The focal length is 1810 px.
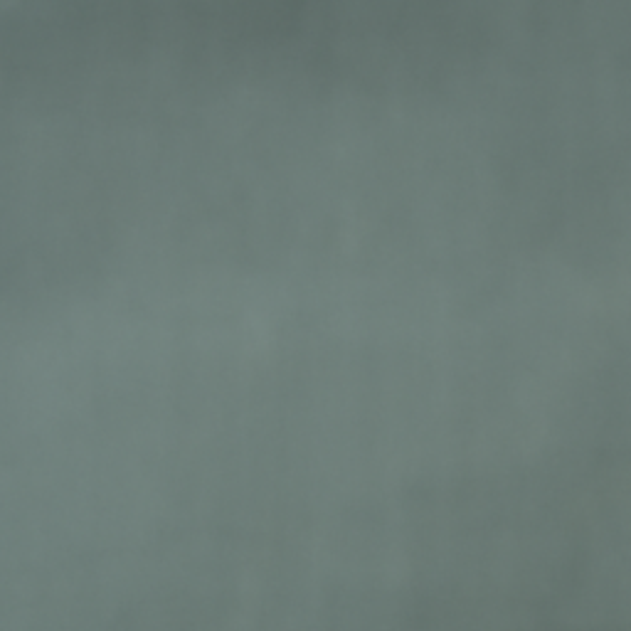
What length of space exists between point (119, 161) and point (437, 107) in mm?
14

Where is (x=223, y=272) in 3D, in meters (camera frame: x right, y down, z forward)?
(-0.004, -0.002, 0.082)

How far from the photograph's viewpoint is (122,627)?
89 mm

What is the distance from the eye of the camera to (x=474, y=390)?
0.275ft

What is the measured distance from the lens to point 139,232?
82 millimetres

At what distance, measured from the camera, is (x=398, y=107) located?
0.079 m

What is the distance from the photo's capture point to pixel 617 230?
81 millimetres

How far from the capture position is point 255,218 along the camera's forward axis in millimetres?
81

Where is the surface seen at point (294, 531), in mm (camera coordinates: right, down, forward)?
(-1, 10, 87)

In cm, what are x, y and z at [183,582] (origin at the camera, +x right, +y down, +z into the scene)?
(-0.6, 1.3, 8.8)

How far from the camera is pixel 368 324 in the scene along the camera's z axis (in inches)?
3.27

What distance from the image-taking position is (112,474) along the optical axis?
0.086 meters

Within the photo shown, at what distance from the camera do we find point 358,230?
0.267 feet
